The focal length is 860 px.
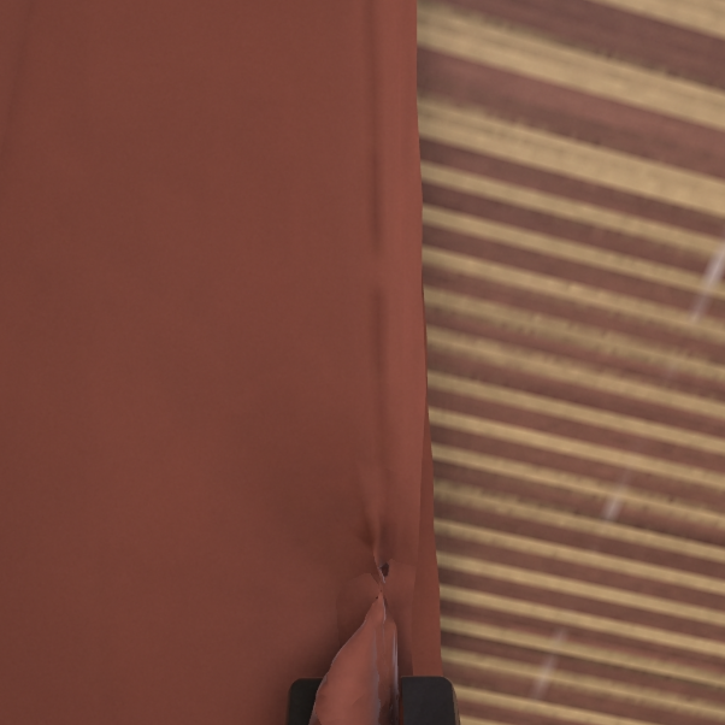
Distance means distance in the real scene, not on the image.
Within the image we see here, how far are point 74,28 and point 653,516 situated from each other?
139 millimetres

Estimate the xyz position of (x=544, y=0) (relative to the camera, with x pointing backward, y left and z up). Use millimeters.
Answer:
(-145, -31, 61)

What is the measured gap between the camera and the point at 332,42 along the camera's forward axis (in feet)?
0.358

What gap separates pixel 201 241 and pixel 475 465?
0.079 metres

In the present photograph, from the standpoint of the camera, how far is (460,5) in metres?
0.144

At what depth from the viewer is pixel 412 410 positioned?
0.376 feet

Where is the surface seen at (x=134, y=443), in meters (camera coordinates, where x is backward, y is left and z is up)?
(-0.126, 0.033, -0.012)

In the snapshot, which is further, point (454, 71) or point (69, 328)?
point (454, 71)

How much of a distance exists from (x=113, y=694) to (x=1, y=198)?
0.077 m

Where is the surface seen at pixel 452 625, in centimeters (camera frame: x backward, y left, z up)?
(-18.3, -1.9, -5.6)

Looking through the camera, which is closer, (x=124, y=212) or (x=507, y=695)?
(x=124, y=212)

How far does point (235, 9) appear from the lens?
11.3 cm

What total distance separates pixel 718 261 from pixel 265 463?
9.5cm

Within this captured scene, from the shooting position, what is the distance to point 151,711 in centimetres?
13.2

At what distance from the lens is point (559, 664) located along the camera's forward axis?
0.612 feet

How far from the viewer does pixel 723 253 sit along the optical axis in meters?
0.159

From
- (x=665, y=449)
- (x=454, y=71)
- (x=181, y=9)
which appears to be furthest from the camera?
(x=665, y=449)

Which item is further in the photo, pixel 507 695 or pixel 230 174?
pixel 507 695

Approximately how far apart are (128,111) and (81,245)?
0.020m

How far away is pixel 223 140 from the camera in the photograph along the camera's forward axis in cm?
11.6

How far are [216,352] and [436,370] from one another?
0.185ft

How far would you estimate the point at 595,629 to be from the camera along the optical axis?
184mm

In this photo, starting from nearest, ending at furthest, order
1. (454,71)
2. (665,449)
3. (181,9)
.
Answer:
(181,9) → (454,71) → (665,449)
